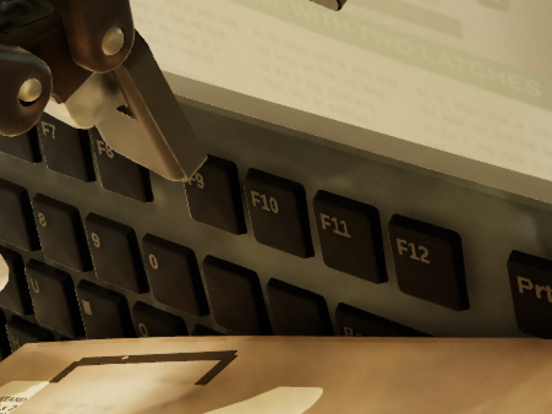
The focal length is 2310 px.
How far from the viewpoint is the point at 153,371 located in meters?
0.464

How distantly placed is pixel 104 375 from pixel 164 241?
30mm

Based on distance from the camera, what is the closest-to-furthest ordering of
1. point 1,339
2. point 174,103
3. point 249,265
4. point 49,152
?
point 174,103
point 249,265
point 49,152
point 1,339

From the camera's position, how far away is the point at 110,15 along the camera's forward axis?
387 millimetres

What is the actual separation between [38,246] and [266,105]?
80 mm

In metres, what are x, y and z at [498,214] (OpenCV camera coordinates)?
(0.039, 0.001, 0.402)

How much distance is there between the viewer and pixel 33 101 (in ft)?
1.270

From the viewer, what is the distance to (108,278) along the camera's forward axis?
492 mm

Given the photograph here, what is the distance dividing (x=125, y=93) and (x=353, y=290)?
62 mm

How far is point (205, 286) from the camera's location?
47.2cm

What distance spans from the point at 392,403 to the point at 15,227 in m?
0.136

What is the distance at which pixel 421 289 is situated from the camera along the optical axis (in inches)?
16.44

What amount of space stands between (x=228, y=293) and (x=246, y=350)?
0.048 ft

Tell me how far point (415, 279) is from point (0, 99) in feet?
0.287

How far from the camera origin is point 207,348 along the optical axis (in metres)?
0.463

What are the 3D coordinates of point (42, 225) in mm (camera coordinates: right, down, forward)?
(-51, 4, 503)

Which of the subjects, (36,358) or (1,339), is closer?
(36,358)

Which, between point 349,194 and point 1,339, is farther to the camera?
point 1,339

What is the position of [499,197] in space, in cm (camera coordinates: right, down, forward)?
(3.9, -0.2, 40.2)

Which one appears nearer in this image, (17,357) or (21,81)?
(21,81)

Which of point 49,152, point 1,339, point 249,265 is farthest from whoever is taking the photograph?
point 1,339

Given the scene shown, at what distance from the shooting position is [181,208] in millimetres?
464

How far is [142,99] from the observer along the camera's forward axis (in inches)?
16.00
